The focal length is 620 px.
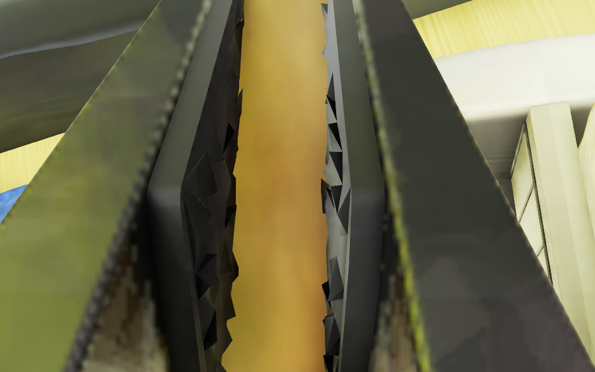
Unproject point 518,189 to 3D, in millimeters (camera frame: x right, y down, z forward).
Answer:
(88, 1, 246)

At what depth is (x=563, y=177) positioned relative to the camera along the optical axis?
19.3 cm

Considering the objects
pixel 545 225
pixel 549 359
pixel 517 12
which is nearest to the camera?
pixel 549 359

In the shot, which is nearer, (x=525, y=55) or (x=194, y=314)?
(x=194, y=314)

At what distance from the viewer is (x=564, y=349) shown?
26mm

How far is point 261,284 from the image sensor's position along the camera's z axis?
6.1 cm

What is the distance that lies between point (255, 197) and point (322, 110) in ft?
0.037

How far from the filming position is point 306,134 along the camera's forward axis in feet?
0.205

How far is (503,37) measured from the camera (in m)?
0.394

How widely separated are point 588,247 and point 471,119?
0.187ft

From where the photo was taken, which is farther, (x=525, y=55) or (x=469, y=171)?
(x=525, y=55)

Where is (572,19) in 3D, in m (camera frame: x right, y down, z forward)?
(0.173, -0.105, 0.387)

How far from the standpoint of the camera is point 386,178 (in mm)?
36

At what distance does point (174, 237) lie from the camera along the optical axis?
38 millimetres

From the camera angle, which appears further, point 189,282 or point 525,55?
point 525,55

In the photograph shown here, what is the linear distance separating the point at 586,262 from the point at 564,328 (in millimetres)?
175

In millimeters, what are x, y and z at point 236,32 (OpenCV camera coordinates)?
(-6, -15, 62)

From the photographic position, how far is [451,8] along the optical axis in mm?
409

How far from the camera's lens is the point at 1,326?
0.027 meters

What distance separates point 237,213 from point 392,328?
0.103 feet

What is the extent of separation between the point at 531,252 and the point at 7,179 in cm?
47.0

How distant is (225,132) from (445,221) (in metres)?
0.028

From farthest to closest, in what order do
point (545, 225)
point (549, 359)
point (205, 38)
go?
point (545, 225) > point (205, 38) > point (549, 359)
